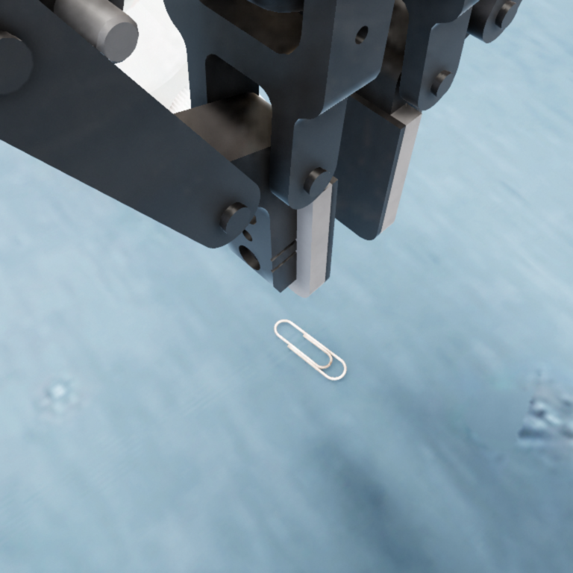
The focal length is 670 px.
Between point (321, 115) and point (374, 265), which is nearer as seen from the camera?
point (321, 115)

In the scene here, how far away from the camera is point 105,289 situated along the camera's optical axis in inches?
8.71

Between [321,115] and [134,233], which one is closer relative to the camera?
[321,115]

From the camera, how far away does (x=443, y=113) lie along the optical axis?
268mm

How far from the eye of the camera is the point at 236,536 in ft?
0.59

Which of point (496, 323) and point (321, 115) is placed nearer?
point (321, 115)

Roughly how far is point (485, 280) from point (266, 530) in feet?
0.36

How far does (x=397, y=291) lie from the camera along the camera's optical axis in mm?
222

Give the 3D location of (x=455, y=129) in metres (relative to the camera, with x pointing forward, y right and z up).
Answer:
(0.263, 0.067, 0.062)

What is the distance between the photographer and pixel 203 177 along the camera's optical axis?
0.09 m

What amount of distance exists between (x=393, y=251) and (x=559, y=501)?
0.306 ft

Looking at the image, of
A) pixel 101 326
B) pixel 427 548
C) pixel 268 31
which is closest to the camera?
pixel 268 31

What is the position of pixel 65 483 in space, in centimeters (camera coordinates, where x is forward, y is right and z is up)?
(18.7, -6.2, -5.5)

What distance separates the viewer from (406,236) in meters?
0.23

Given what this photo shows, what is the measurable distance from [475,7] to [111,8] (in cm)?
8.3

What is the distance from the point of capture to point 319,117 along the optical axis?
10.1cm

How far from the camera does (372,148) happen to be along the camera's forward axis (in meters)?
0.14

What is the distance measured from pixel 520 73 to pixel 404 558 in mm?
204

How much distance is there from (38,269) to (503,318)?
0.15 meters

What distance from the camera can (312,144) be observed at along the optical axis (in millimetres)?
104

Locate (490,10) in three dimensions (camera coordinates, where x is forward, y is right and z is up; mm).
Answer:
(122, 37, 51)

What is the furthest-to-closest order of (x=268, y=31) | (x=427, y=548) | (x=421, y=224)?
(x=421, y=224), (x=427, y=548), (x=268, y=31)

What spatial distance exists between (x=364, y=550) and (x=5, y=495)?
0.10 metres
